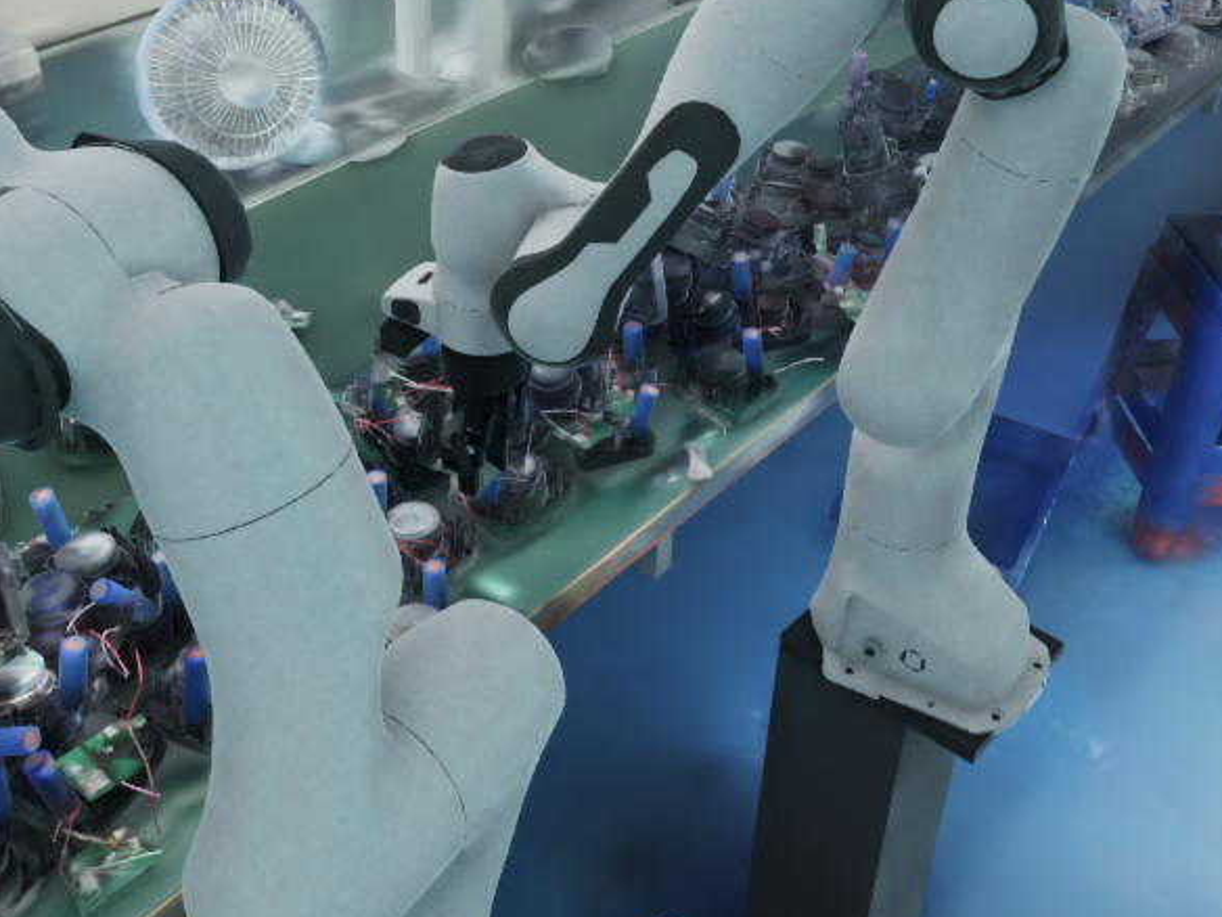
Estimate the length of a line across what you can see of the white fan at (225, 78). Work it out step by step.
Physical size ≈ 25.5 cm
Edges: (136, 94), (328, 61)
Size in the image = sqrt((328 - 136)^2 + (94 - 61)^2) = 195 px
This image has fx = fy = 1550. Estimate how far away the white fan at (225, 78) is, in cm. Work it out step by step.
Depth = focal length * physical size / size in the image = 1550 * 25.5 / 195 = 202.7 cm
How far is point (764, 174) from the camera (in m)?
2.199
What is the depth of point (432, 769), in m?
0.824
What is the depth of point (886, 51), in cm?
261.0
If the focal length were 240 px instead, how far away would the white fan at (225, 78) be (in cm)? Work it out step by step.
Depth = focal length * physical size / size in the image = 240 * 25.5 / 195 = 31.4 cm
